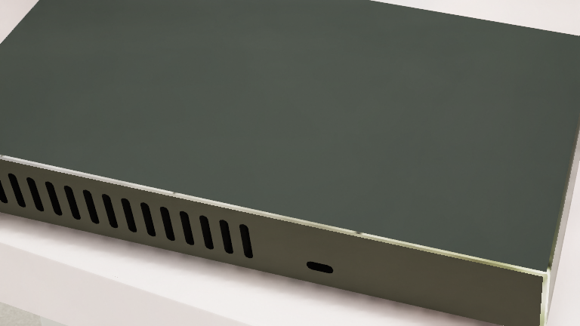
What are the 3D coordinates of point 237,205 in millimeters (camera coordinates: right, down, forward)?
(-12, 10, 276)

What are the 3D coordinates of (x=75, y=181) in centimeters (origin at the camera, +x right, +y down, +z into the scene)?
(-5.2, 0.4, 28.7)

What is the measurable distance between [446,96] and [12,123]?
0.366ft

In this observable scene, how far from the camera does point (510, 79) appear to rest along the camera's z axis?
31.5 cm

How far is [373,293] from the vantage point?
28.2 centimetres

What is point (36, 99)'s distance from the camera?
0.307 meters

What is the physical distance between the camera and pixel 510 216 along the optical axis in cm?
27.4

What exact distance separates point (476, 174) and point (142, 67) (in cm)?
9.5

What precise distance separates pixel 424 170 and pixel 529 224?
1.15 inches

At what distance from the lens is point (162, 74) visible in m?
0.316

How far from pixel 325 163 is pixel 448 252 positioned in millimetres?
41

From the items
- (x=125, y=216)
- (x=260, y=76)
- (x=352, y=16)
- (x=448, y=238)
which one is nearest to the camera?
(x=448, y=238)

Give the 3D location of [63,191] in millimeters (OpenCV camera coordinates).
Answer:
(-55, 7, 291)

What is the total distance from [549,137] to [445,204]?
1.50 inches

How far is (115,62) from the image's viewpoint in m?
0.320

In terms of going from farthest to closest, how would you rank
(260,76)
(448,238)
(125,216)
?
(260,76) → (125,216) → (448,238)

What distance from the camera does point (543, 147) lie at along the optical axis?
0.294m

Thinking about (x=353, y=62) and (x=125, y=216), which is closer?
(x=125, y=216)

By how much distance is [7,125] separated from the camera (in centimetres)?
29.9

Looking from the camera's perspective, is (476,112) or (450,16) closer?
(476,112)

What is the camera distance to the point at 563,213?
279mm

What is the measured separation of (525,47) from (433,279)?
8.6 cm

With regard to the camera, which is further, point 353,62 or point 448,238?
point 353,62
